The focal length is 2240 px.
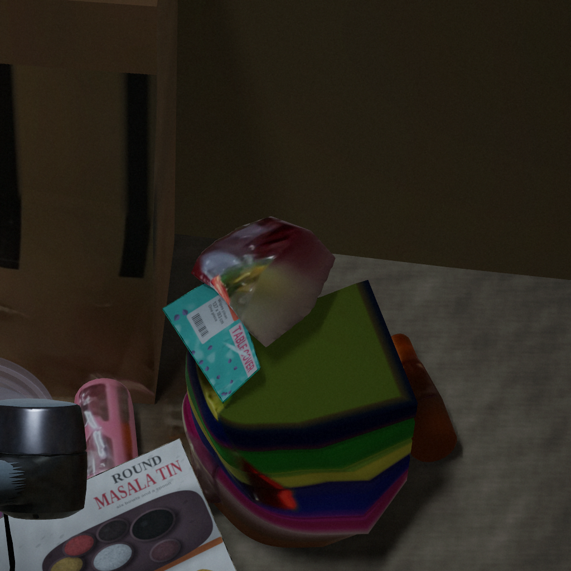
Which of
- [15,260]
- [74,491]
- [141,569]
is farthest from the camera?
[15,260]

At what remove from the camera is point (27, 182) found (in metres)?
2.730

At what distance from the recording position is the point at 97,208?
9.037ft

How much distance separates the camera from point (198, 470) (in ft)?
9.428

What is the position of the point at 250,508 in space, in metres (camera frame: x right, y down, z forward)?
(-0.044, 0.278, 2.788)

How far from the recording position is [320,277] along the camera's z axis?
2792 millimetres

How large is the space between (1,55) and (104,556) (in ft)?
1.986

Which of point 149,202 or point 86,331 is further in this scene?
point 86,331

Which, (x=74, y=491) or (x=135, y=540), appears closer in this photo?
(x=74, y=491)

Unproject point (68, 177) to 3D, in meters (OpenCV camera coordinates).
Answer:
(-0.263, -0.131, 2.720)

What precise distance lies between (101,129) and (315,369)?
15.55 inches

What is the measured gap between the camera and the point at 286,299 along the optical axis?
108.34 inches

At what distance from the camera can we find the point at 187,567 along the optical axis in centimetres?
264.3

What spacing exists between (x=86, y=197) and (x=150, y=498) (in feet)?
1.229

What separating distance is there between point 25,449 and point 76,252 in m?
0.680

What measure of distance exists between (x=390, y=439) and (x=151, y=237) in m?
0.387

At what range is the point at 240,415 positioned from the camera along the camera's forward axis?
2.696 m

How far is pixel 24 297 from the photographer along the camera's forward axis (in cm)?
287.9

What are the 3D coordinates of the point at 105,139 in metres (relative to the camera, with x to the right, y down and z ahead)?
(-0.215, -0.174, 2.671)

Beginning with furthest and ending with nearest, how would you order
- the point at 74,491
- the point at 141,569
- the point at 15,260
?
the point at 15,260, the point at 141,569, the point at 74,491

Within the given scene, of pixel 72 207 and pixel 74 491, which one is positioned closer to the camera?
pixel 74 491

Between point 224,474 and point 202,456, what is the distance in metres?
0.048

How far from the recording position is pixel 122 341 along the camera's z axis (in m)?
2.928
